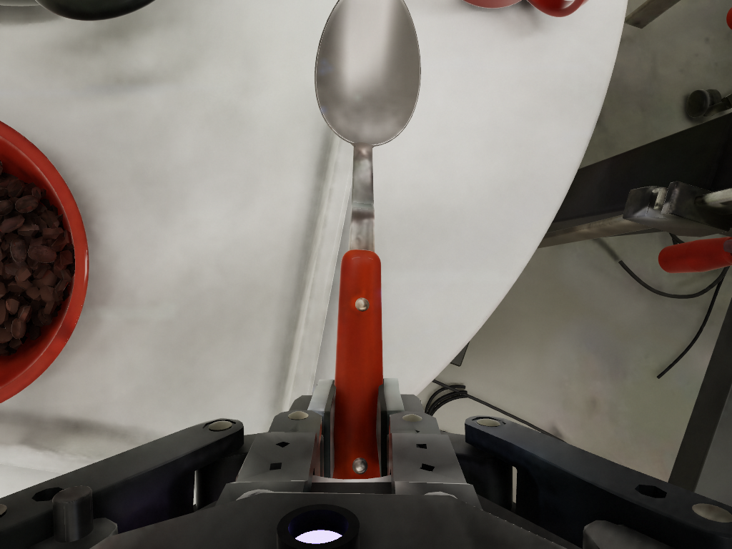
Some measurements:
distance from camera to the red-handled spoon located at x=347, y=81? Answer in cm.
About 19.2 centimeters.

Is point x=539, y=20 in excess of 22 centimeters from the lens?
Yes.

Is the distance from the camera to point x=452, y=475 smaller than the distance from the camera to point x=449, y=28?
Yes.

Compare the depth of point x=603, y=383 and point x=261, y=337. Which is farther?
Point x=603, y=383.

What's the camera depth reading for point x=437, y=192? Answer in cm.
About 32.5 centimeters.

